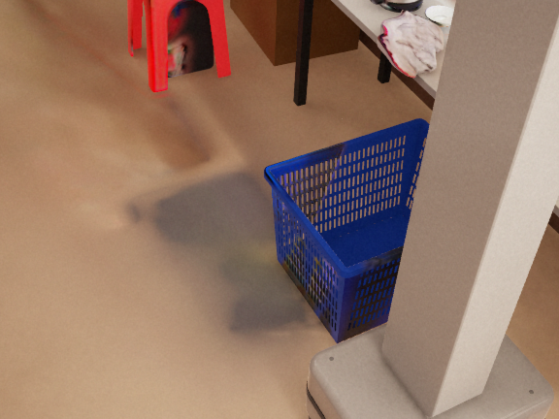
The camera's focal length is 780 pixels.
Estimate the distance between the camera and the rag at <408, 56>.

2.2 m

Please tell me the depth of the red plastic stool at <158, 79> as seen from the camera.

3.2 m

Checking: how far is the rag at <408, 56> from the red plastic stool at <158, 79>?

1.4 m

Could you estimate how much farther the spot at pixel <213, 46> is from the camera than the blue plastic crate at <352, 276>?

1.1 m

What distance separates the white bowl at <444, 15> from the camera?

2.4 m

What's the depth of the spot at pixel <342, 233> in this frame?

2.7 m

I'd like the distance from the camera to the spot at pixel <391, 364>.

1.9 m

